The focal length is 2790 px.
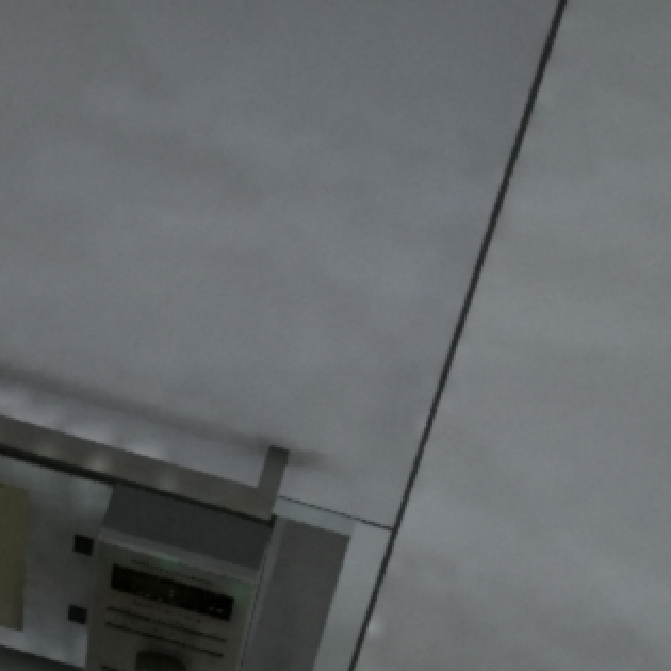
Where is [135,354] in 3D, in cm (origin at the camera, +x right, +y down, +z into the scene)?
(-9.0, 0.9, 125.0)

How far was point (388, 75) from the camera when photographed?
1.027 m

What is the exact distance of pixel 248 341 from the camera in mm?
1215

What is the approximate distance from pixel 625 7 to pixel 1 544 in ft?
2.709

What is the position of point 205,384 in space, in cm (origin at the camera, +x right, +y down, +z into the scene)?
(-5.9, 2.2, 125.7)

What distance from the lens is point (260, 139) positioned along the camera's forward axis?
3.549 ft

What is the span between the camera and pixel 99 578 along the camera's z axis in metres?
1.496

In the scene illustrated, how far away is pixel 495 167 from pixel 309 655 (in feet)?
2.379

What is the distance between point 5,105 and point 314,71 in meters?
0.142

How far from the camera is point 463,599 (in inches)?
54.13

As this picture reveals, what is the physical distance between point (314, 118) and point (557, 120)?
0.096 metres

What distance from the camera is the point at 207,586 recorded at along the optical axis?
147.1cm

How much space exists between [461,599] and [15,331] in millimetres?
271

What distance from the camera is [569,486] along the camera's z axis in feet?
4.107

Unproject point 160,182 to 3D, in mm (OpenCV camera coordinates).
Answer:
(-70, -62, 1125)

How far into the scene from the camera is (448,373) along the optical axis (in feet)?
3.924

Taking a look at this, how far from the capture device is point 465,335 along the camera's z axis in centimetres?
116.6
